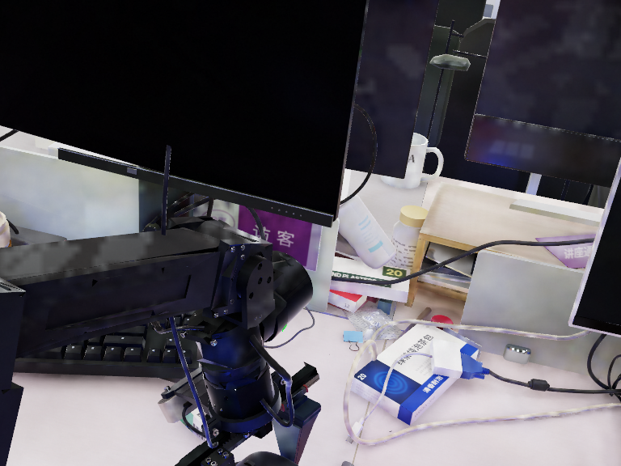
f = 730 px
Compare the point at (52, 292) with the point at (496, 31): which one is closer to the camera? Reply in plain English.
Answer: In the depth comparison of the point at (52, 292) and the point at (496, 31), the closer one is the point at (52, 292).
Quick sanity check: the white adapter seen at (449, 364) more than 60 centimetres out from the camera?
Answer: yes
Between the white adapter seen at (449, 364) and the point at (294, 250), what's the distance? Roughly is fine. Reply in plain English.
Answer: The Euclidean distance from the white adapter seen at (449, 364) to the point at (294, 250) measures 27 centimetres.
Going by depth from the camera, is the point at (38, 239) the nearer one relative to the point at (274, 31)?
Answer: no
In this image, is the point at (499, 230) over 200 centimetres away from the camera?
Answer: no
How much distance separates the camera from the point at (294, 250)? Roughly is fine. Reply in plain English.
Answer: The estimated depth of the point at (294, 250) from the camera is 104 centimetres.
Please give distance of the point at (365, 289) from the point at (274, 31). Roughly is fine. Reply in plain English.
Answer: The vector from the point at (365, 289) to the point at (274, 31) has a length of 46 centimetres.
